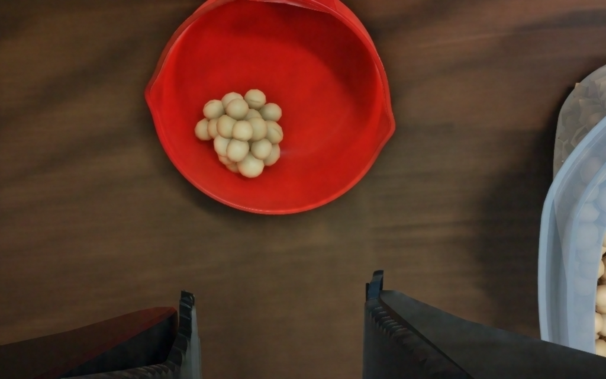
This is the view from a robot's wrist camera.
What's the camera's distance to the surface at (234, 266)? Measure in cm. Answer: Around 25.5 cm.
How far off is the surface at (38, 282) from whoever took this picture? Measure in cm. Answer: Somewhere near 26.1 cm.
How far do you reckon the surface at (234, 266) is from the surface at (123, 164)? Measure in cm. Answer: Estimated: 5.2 cm.
